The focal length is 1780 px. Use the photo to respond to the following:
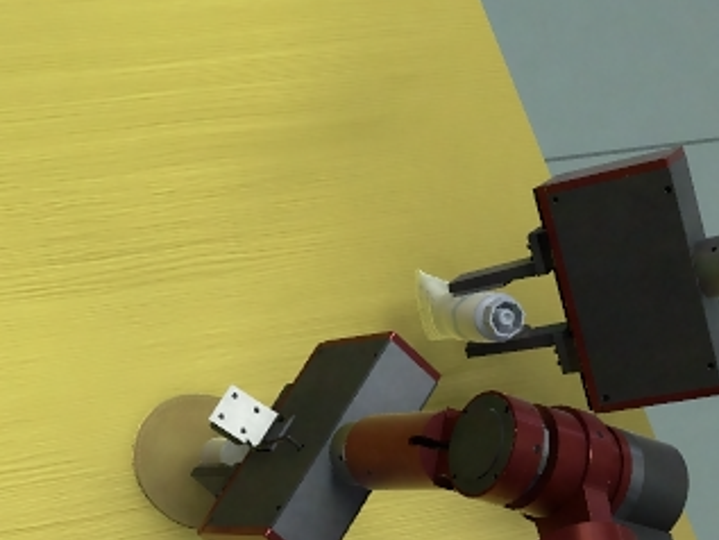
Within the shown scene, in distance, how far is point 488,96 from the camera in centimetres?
143.3

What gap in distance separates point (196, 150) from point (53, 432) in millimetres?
258

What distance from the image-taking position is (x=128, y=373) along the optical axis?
3.963ft

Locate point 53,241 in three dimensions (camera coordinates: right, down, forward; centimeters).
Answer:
(-21.4, -2.1, 123.7)

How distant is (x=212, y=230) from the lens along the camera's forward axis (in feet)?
4.220

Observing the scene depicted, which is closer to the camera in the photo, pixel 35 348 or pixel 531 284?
pixel 35 348

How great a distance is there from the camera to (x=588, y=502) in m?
0.912

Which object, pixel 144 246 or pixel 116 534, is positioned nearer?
pixel 116 534

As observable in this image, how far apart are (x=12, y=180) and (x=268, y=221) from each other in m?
0.190

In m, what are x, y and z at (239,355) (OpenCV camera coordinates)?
(-0.084, 0.059, 1.244)

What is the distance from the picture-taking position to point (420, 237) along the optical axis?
4.414 ft

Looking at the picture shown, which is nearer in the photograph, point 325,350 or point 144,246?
point 325,350

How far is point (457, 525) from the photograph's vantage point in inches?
48.75

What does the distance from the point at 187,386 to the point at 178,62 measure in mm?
270

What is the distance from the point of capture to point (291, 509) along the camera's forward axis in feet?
3.301

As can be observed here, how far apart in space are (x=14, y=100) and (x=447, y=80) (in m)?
0.349

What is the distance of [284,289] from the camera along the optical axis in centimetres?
128.3
